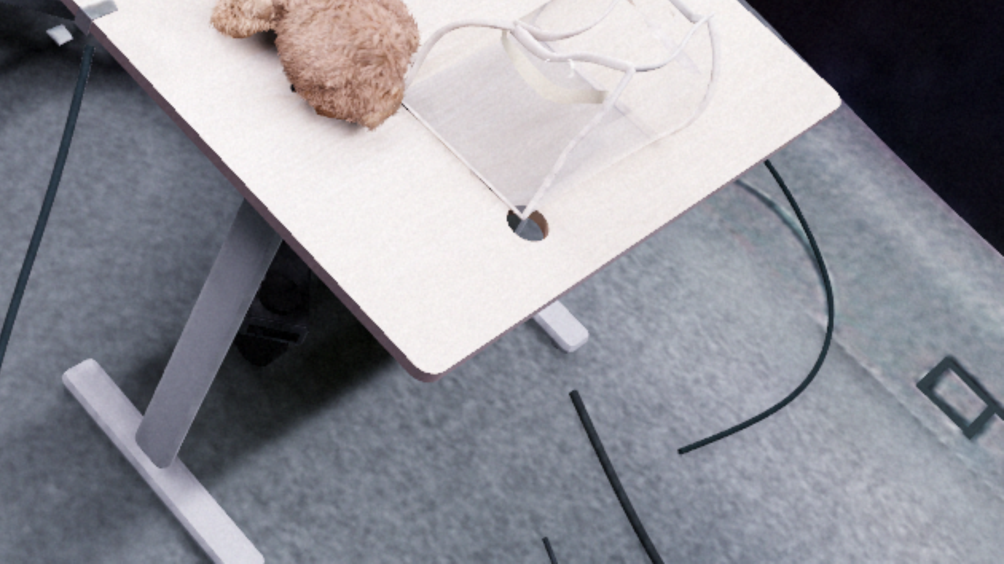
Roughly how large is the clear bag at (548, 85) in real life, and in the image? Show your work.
True span ≈ 32.2 cm
Edges: (444, 146), (687, 6)
Apparent span = √((687 - 444)² + (146 - 6)²) = 280 px
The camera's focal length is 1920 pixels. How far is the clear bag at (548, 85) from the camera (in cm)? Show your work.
Distance from the camera = focal length · true span / apparent span = 1920 · 32.2 / 280 = 220.8 cm
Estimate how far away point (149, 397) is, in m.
2.478
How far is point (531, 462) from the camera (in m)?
2.622
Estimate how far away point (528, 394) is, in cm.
270.1
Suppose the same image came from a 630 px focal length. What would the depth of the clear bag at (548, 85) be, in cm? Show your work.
Distance from the camera = focal length · true span / apparent span = 630 · 32.2 / 280 = 72.5 cm
